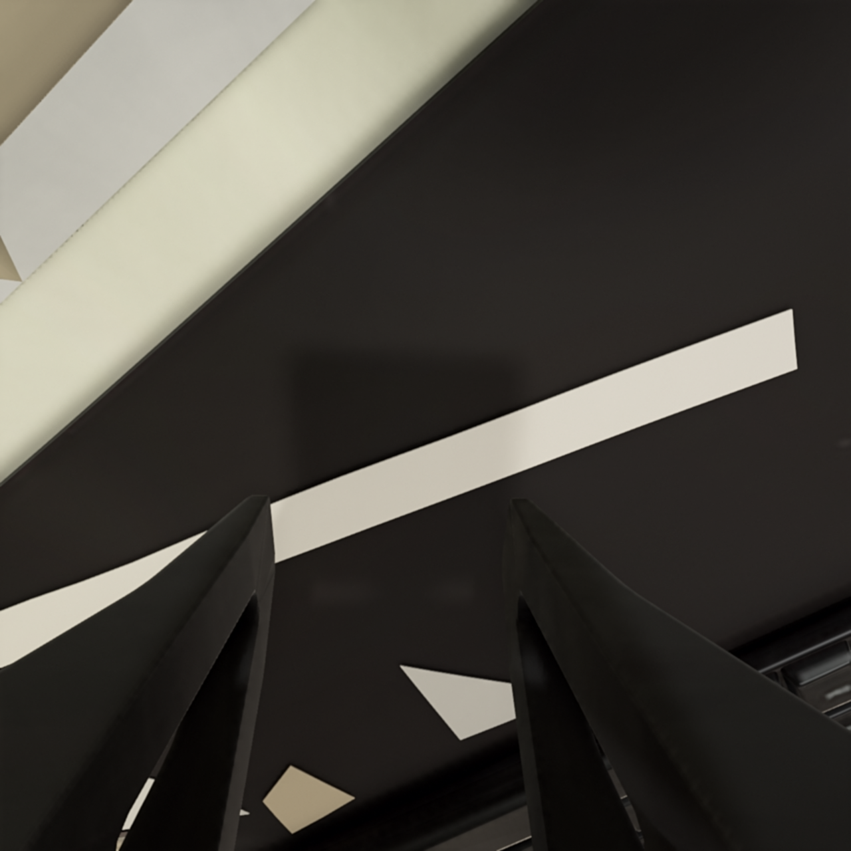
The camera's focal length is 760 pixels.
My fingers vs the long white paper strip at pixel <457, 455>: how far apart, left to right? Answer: 1.3 cm to the right, approximately.
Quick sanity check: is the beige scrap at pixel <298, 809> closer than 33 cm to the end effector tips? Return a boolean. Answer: True
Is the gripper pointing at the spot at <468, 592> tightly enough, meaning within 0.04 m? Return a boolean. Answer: False
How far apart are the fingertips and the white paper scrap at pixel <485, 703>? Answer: 10.0 cm.
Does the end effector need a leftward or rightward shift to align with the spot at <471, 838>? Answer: Hmm, right.
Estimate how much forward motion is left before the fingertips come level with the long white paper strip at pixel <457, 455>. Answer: Still 3.5 cm.
